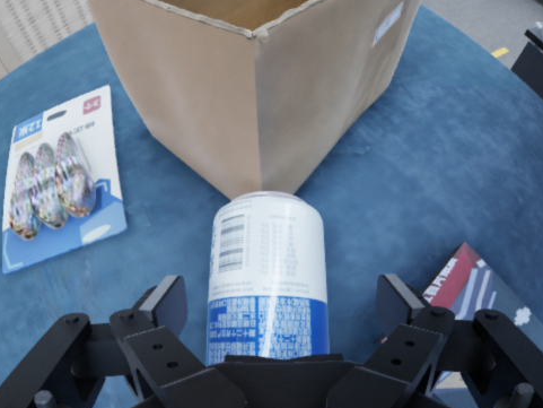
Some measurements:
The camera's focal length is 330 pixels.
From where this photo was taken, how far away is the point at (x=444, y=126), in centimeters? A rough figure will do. ~28 cm
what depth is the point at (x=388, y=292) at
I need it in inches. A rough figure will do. ~5 in
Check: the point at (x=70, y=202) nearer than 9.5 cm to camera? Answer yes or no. no
